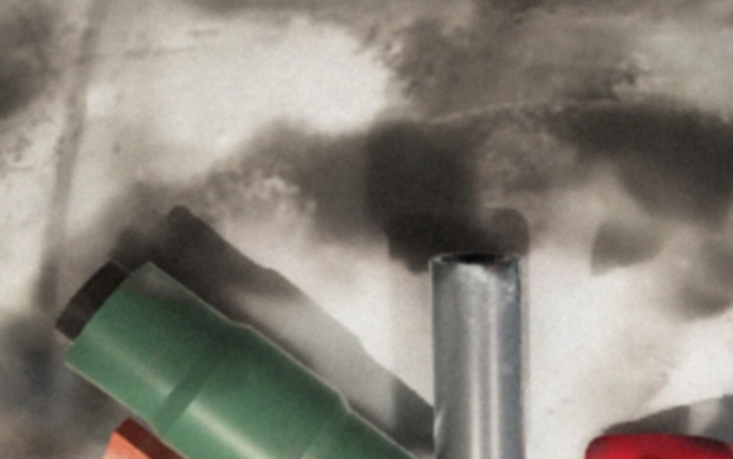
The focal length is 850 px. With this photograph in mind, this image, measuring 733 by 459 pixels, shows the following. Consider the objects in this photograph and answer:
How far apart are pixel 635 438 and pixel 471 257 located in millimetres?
69

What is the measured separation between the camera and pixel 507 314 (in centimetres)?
21.6

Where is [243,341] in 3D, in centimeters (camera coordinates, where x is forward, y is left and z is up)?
(21.9, 3.1, -2.9)

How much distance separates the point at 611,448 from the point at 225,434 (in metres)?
0.11

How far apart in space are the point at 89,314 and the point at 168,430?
0.03 meters

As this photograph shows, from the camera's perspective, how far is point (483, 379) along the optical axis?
216 millimetres

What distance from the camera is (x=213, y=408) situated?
0.21m

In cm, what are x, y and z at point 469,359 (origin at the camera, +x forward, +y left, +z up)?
(21.6, -2.7, -3.3)

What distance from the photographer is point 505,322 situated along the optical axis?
0.708 ft

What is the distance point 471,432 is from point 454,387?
0.01 m

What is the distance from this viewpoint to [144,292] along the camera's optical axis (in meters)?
0.22

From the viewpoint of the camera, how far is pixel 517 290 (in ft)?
0.71

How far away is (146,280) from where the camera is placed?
8.62 inches

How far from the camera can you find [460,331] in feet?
0.71

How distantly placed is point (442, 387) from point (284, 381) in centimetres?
4.1

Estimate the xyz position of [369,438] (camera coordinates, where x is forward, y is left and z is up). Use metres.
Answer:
(0.223, -0.001, -0.055)

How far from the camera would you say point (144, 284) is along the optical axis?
0.22 m
